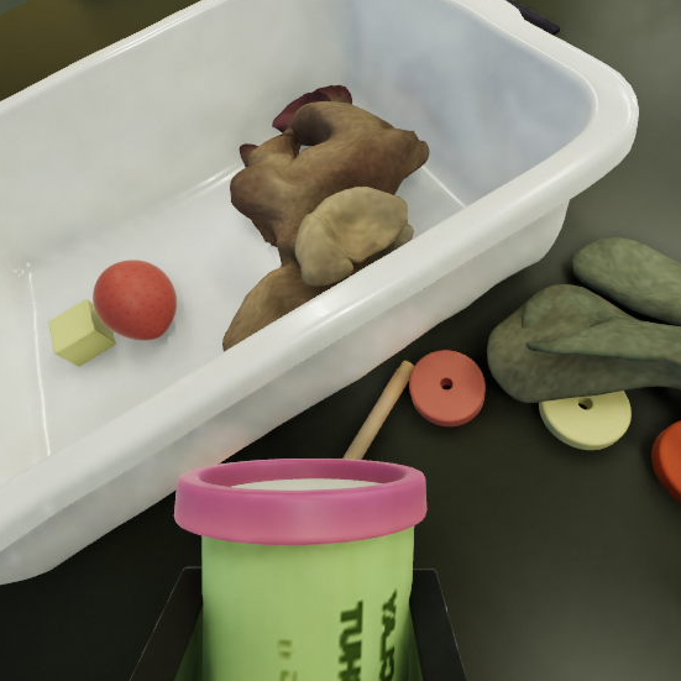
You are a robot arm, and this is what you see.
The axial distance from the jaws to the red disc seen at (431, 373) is 5.3 inches.
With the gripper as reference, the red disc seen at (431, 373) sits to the right.
